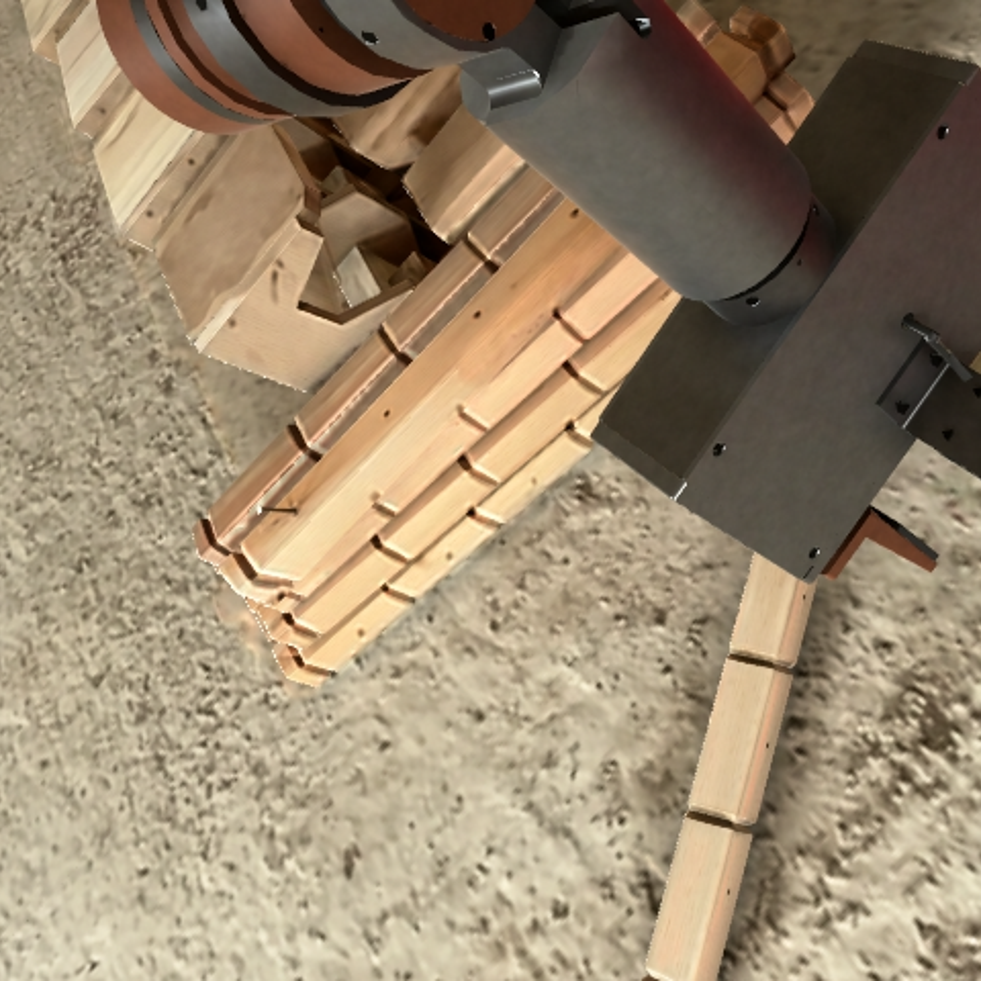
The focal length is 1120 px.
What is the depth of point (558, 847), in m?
0.567
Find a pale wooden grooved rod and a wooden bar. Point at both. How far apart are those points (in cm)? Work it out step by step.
Pale wooden grooved rod: pixel (702, 922), depth ≈ 49.3 cm
Wooden bar: pixel (473, 475), depth ≈ 60.6 cm
Offset across the image ≈ 22.7 cm
Depth offset = 60.6 - 49.3 = 11.3 cm
Straight-line distance = √(offset across the image² + depth offset²) = √(22.7² + 11.3²) = 25.4 cm
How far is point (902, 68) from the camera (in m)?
0.319
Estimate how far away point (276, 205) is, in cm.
54.9
